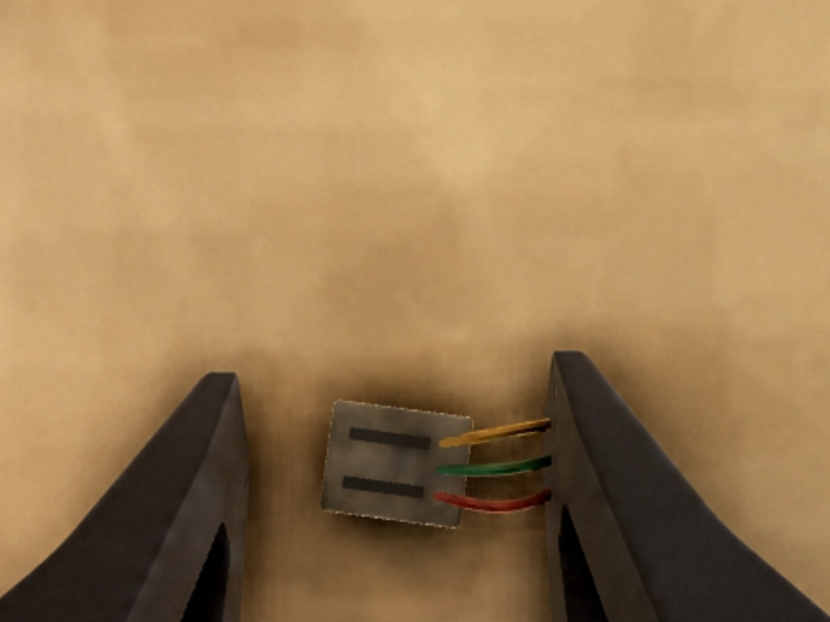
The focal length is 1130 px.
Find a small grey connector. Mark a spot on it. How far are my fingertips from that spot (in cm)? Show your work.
Where the fingertips would meet: pixel (394, 402), depth ≈ 11.6 cm
Small grey connector: pixel (405, 481), depth ≈ 11.1 cm
Forward = object depth - fingertip depth = 11.1 - 11.6 = -0.5 cm
Right of the fingertips ≈ 0.1 cm
Down from the fingertips ≈ 0.7 cm
Total distance = sqrt(forward^2 + right^2 + down^2) = sqrt((-0.5)^2 + 0.1^2 + 0.7^2) = 0.9 cm
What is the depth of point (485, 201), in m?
0.123
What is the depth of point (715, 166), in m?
0.123
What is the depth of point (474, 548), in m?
0.120
